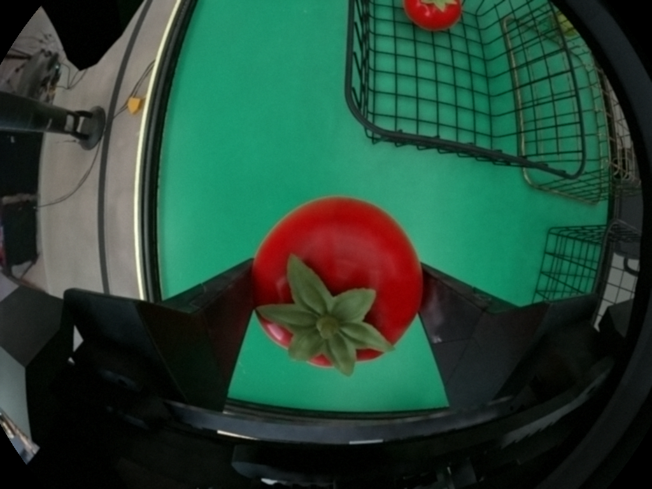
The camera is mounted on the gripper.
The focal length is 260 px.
Q1. At what distance from the camera does the copper-coloured wire basket located at (553,191) appear (m)? Answer in a sentence.
A1. The camera sees the copper-coloured wire basket located at (553,191) at a depth of 0.253 m.

Q2. 0.03 m of clearance, enough for the red tomato located at (343,255)? Yes or no?
A2. no

Q3. Compute the norm of the vector from the red tomato located at (343,255) to the copper-coloured wire basket located at (553,191). I need it in m. Answer in a sentence.
A3. A straight line from the red tomato located at (343,255) to the copper-coloured wire basket located at (553,191) would be 0.367 m long.

